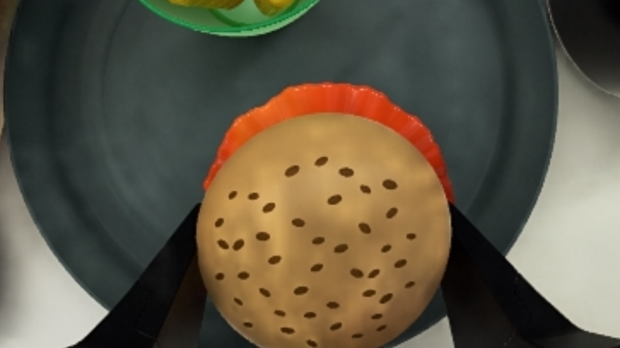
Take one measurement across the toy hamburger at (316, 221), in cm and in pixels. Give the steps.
Actual size ≈ 6.0 cm
Endpoints: (199, 212), (450, 232)
Size in the image = √((450 − 199)² + (232 − 212)²) = 252 px
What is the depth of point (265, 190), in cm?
10.0
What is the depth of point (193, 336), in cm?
11.3
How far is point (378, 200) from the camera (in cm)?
9.6
